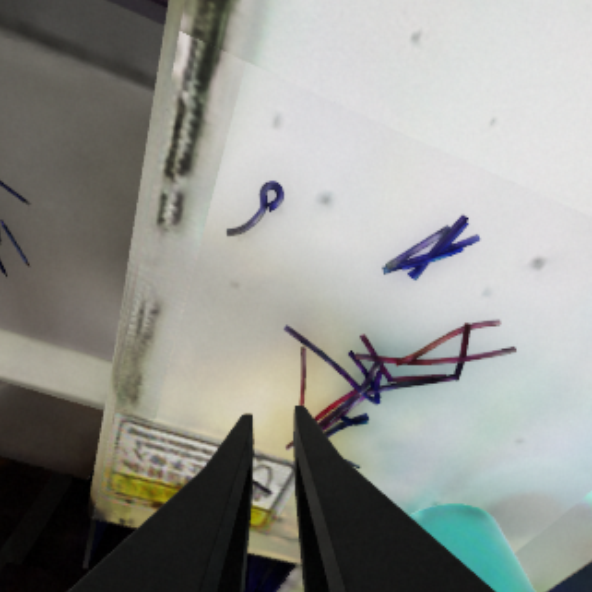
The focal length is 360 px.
Q1. Could you check which is nearer to the camera, the spot at (390,410) or the spot at (98,559)?
A1. spot at (390,410)

Q2. What distance is there between the spot at (390,410) and the spot at (583,207), in centimeters? Digits only.
A2. 8.9

Q3. Give me the depth of the spot at (273,443). Answer in centimeters. Digits only.
A3. 14.7

Q4. What's the distance to the spot at (52,487) from the camera position, in centimeters? Digits only.
A4. 23.0

